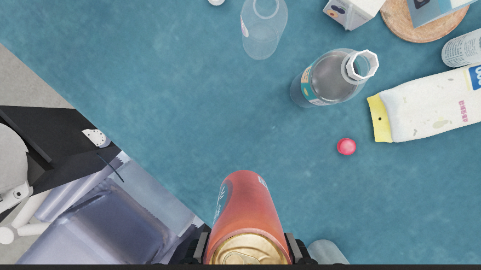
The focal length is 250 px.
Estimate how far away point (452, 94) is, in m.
0.412
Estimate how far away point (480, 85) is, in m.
0.409
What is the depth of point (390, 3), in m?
0.427
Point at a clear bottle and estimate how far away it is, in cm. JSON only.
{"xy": [260, 19], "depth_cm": 30.2}
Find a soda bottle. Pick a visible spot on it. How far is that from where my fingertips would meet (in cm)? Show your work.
Where the fingertips would meet: pixel (246, 245), depth ~ 19.6 cm
Soda bottle: pixel (343, 84), depth ~ 25.6 cm
Ahead = object depth - fingertip depth = 25.6 - 19.6 = 6.0 cm
Right of the fingertips ~ 9.9 cm
Down from the fingertips ~ -14.2 cm
Distance = sqrt(ahead**2 + right**2 + down**2) = sqrt(6.0**2 + 9.9**2 + (-14.2)**2) = 18.3 cm
